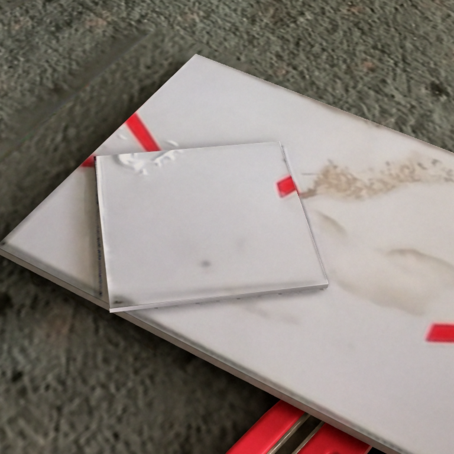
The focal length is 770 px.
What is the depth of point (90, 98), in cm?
42.1
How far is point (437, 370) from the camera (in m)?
0.305
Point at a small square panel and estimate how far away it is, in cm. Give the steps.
Location: (170, 219)
Opposite edges: (101, 234), (303, 212)
Size in the image = sqrt((303 - 101)^2 + (234 - 212)^2) = 203 px
Actual size: about 9.2 cm
Depth = focal length * actual size / size in the image = 770 * 9.2 / 203 = 34.9 cm
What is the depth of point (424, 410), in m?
0.293
